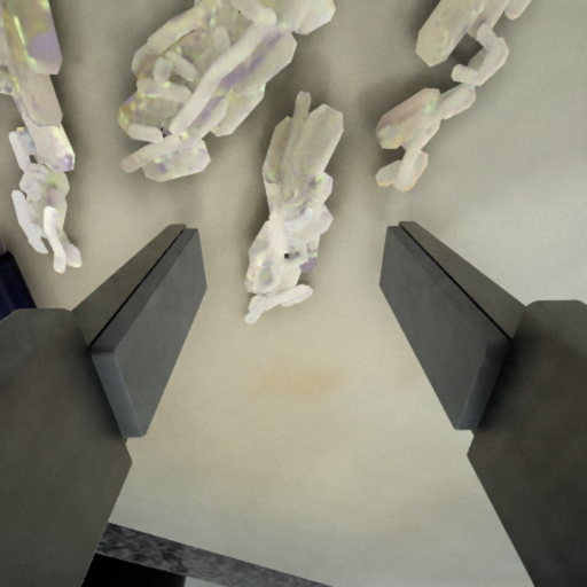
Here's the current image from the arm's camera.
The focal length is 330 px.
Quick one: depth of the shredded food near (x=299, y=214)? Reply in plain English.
Depth: 0.091 metres.
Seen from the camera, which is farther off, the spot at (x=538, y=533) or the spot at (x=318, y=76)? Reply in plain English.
The farther one is the spot at (x=318, y=76).
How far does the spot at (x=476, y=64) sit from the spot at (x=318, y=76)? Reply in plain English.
0.038 metres
